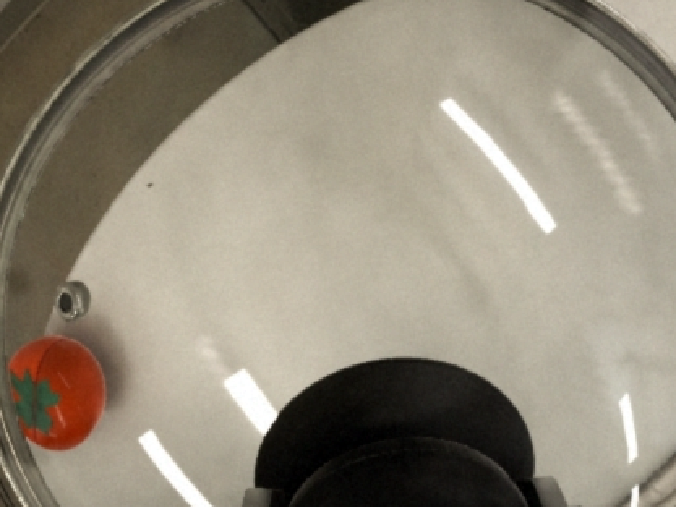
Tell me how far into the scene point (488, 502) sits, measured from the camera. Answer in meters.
About 0.064 meters
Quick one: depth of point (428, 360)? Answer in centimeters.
About 8.6 centimeters
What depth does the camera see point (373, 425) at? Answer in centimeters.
About 8.2 centimeters
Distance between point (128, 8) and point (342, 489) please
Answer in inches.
About 44.3 inches
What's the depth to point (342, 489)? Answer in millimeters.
About 65 millimeters
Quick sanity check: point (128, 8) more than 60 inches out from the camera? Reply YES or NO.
NO
